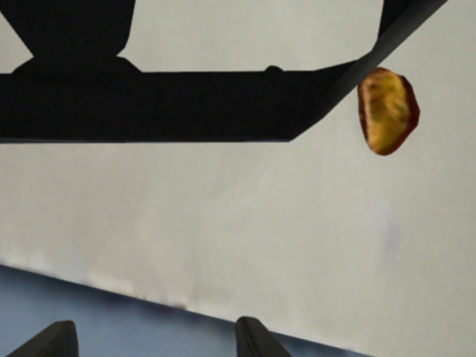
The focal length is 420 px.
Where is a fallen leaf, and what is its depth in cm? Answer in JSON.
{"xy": [383, 124], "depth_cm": 16.8}
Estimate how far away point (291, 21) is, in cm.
17.9
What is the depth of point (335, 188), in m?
0.165
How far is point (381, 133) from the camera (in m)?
0.168
